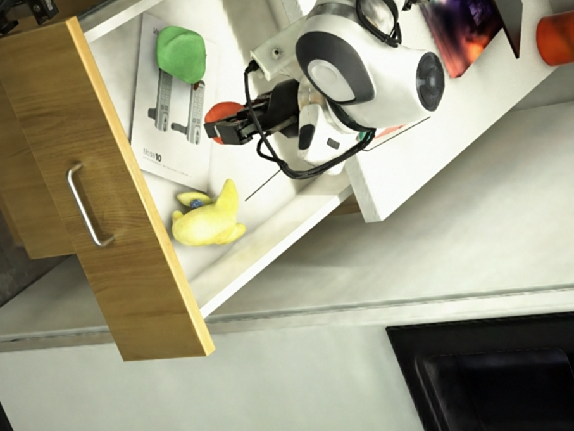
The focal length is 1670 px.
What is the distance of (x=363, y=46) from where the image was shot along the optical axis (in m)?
1.90

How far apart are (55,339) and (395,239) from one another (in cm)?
57.4

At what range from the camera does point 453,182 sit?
8.574 ft

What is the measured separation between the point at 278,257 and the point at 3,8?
0.74 metres

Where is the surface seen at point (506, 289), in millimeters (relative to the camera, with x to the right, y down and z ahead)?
(281, 95, 2132)

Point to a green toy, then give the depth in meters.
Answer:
[176, 43], 2.196 meters

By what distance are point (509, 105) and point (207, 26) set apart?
1.781ft

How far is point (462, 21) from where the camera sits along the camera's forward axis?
98.37 inches

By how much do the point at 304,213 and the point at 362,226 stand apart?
25.4cm

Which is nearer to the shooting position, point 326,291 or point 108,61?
point 108,61

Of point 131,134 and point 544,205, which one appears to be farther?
point 544,205

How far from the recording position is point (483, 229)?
2.37m

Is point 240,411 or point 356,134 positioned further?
point 240,411

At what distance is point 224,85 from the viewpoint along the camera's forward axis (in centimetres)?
234.3

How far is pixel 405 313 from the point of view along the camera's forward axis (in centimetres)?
218.1

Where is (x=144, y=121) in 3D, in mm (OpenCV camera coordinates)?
(-188, -124, 2205)

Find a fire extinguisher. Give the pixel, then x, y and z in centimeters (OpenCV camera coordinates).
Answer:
(561, 31), at (43.7, -29.2, 265.4)

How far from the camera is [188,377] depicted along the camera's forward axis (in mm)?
2451

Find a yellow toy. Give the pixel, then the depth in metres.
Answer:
[212,226], 2.205 metres

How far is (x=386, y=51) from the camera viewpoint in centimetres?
191.0
